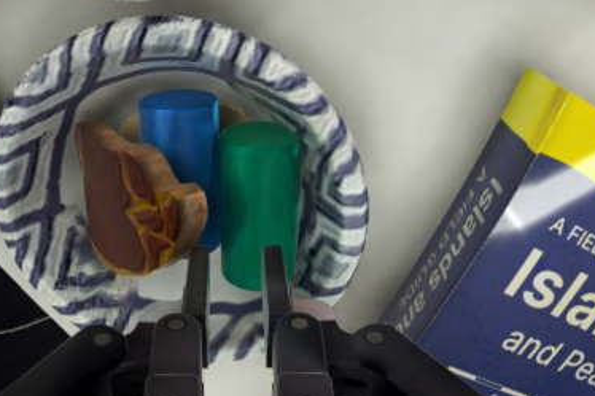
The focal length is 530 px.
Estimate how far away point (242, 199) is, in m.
0.19
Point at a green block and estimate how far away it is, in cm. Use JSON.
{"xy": [244, 150], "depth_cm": 17.7}
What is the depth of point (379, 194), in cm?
21.8
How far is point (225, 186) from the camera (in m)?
0.19
